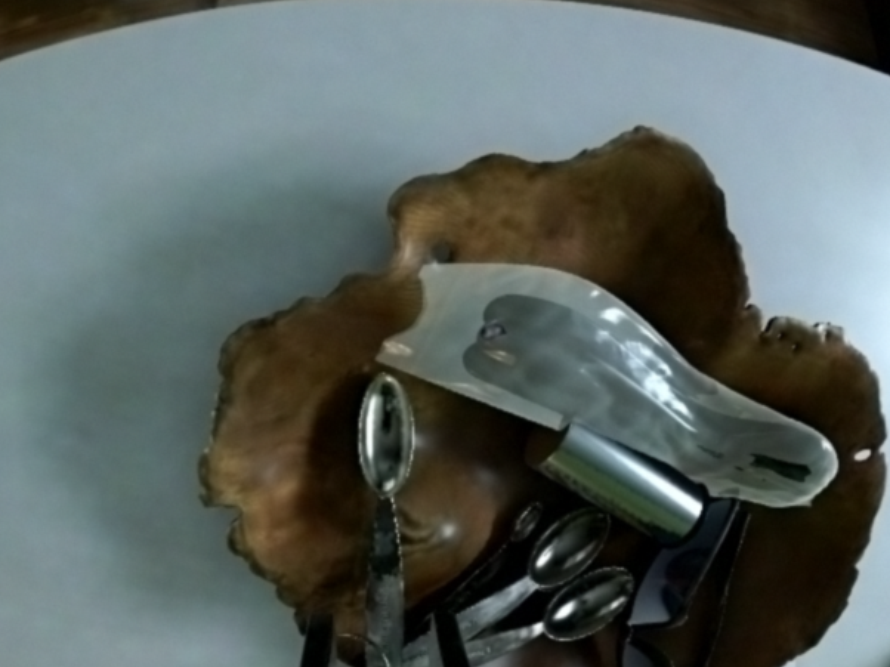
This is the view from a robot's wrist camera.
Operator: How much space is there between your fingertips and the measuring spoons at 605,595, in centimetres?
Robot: roughly 13.5 cm
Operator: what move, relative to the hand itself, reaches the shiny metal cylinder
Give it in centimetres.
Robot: right by 7.4 cm, then up by 4.0 cm, then forward by 4.7 cm
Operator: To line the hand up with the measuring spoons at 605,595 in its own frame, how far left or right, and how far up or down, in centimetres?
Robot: right by 10.6 cm, then down by 4.1 cm
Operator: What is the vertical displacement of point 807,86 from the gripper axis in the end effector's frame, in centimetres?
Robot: up by 21.6 cm
